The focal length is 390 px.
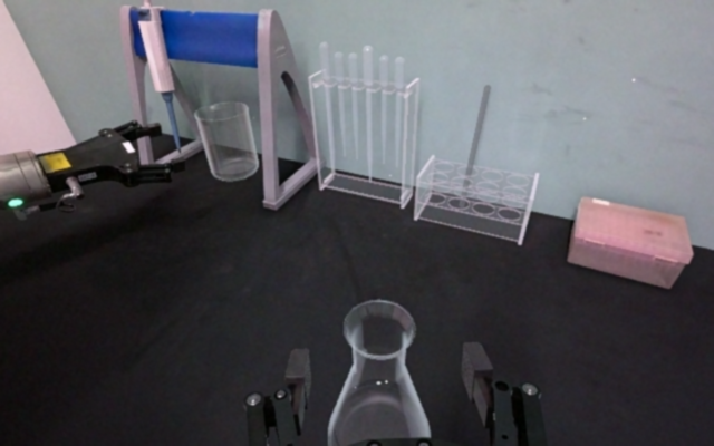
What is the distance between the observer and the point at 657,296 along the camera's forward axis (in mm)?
454

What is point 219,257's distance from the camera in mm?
536

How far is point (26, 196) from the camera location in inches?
16.96

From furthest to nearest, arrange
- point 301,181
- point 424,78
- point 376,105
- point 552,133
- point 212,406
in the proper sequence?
1. point 301,181
2. point 376,105
3. point 424,78
4. point 552,133
5. point 212,406

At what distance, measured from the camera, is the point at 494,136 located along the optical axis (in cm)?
56.8

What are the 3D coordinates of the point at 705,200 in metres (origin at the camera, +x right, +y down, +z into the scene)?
(0.443, -0.029, 0.492)

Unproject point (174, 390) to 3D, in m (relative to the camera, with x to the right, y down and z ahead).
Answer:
(-0.177, 0.163, 0.376)

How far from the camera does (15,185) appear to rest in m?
0.418

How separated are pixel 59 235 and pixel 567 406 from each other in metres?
0.700

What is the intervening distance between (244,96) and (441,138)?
38.7 centimetres

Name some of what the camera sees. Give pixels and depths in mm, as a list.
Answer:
- tall clear rack (408, 143): 564 mm
- erlenmeyer flask (380, 378): 248 mm
- pink pipette tip box (643, 241): 449 mm
- low test tube rack (475, 209): 599 mm
- clear glass beaker (233, 147): 667 mm

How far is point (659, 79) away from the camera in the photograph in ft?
1.465

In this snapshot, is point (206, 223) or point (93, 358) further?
point (206, 223)

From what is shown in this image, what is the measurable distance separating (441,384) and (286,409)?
0.268m

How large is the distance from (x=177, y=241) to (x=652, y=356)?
0.597m

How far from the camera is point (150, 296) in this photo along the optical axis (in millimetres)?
480

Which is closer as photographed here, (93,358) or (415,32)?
(93,358)

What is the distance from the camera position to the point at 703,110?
1.458 ft
